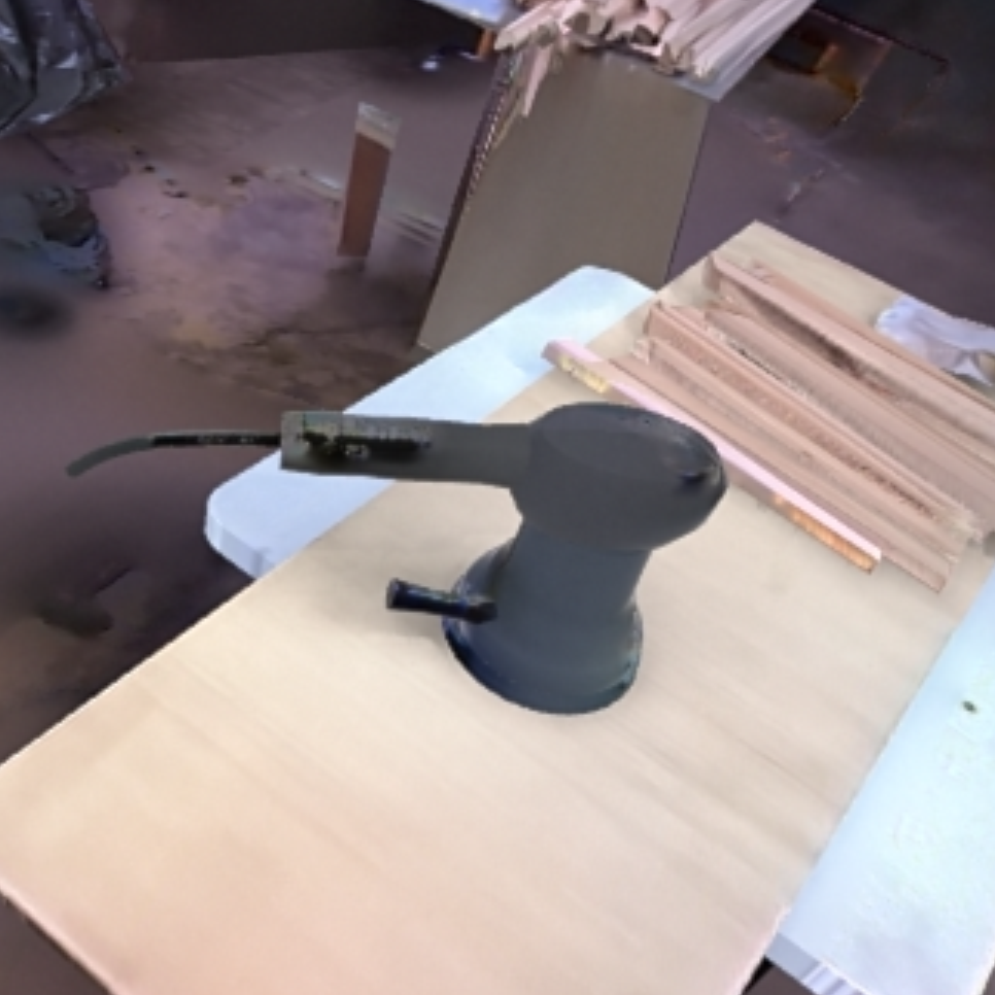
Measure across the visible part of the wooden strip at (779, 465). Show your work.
Actual size ≈ 28.0 cm
Endpoints: (615, 356), (948, 578)
Size in the image = √((948 − 615)² + (578 − 356)²) = 400 px
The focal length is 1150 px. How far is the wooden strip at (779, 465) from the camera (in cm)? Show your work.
Depth = focal length × actual size / size in the image = 1150 × 28.0 / 400 = 80.5 cm
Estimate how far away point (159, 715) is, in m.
0.586
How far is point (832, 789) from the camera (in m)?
0.634
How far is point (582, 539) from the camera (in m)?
0.575
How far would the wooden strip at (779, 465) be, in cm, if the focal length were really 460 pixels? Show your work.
Depth = focal length × actual size / size in the image = 460 × 28.0 / 400 = 32.2 cm
